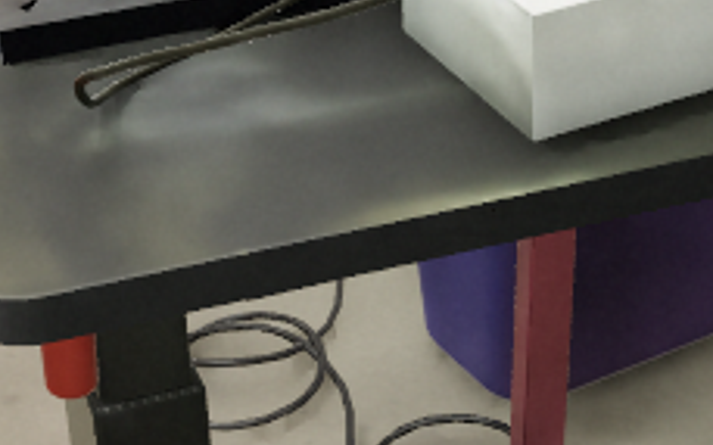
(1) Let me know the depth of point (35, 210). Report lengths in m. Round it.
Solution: 0.7 m.
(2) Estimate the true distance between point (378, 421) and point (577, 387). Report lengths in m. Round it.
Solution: Roughly 0.2 m.
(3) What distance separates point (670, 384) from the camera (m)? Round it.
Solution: Looks like 2.1 m.
